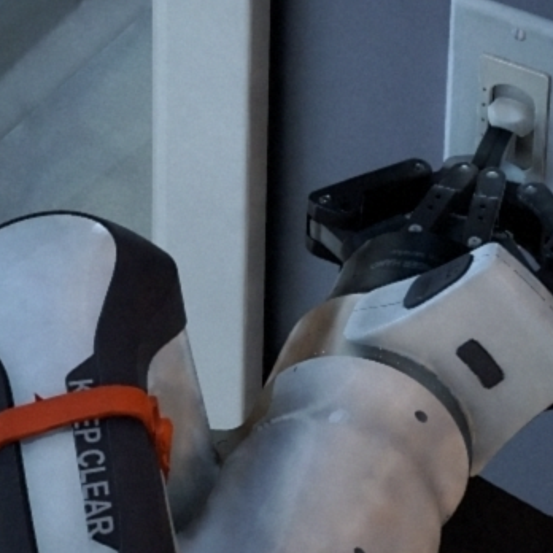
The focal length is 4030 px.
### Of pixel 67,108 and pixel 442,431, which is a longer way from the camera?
Pixel 67,108.

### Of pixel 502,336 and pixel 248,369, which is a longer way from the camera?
Pixel 248,369.

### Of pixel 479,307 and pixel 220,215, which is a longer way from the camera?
Pixel 220,215.

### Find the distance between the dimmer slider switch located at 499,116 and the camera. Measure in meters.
1.73 meters.

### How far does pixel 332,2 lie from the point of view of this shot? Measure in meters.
1.77 meters.

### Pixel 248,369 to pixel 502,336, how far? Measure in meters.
0.37 meters.

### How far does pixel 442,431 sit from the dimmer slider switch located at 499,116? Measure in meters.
0.23 meters.

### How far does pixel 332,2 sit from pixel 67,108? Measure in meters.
1.93 meters.

